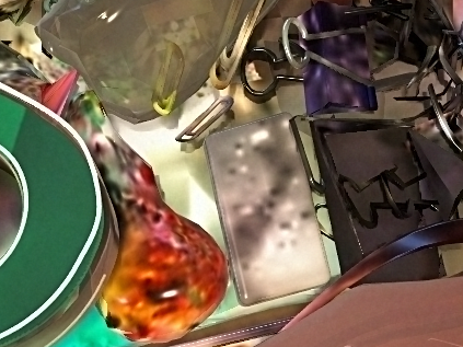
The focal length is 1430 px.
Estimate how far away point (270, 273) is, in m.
0.359
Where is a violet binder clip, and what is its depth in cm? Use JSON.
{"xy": [334, 64], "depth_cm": 35.5}
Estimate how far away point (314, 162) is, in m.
0.373
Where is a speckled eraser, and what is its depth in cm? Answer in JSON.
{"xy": [262, 176], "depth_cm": 36.2}
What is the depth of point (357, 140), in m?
0.367
